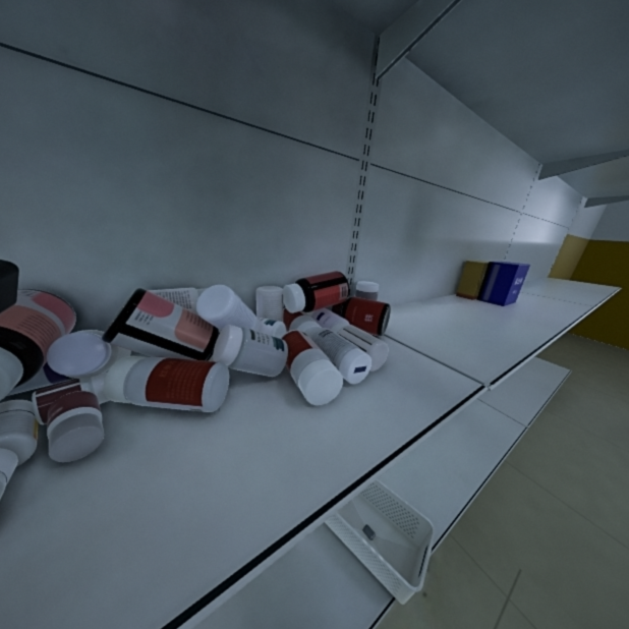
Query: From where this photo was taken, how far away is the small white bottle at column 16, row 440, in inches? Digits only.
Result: 6.3
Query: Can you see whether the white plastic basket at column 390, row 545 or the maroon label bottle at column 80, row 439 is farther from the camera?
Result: white plastic basket
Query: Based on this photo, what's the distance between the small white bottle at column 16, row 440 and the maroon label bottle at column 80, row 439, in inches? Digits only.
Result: 1.5
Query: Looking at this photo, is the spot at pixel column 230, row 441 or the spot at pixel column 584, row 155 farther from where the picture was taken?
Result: spot at pixel column 584, row 155
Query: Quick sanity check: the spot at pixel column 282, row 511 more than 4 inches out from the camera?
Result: yes
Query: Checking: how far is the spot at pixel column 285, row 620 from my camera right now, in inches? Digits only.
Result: 18.2
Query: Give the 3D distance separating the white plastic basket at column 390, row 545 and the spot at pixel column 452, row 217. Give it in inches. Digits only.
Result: 35.6
